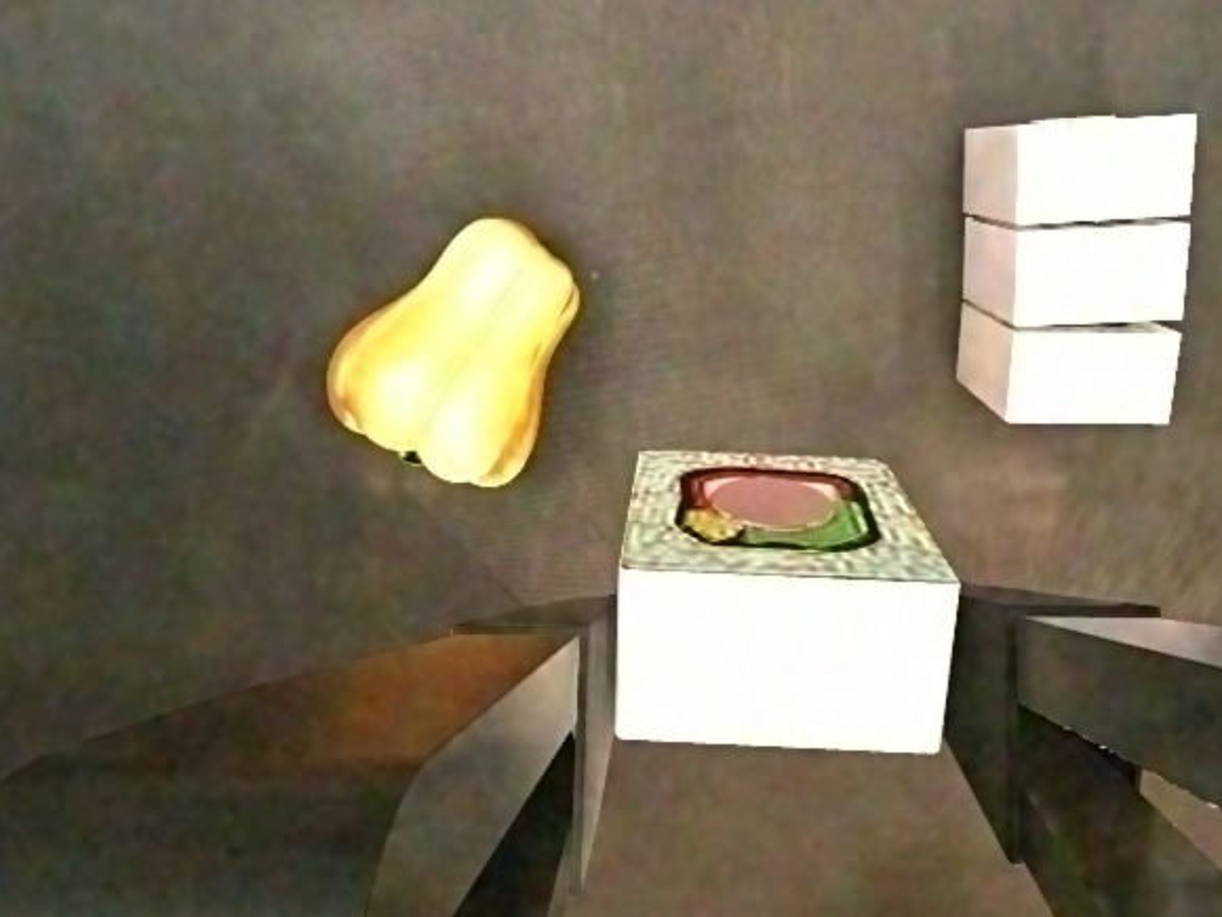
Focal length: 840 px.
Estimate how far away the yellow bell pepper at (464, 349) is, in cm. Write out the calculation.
Actual size ~ 5.8 cm
Edges: (398, 457), (535, 236)
Size in pixels = sqrt((535 - 398)**2 + (457 - 236)**2) = 260 px
Depth = focal length * actual size / size in pixels = 840 * 5.8 / 260 = 18.7 cm
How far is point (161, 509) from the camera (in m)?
0.24
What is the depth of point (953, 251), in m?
0.22
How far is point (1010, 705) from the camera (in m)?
0.09
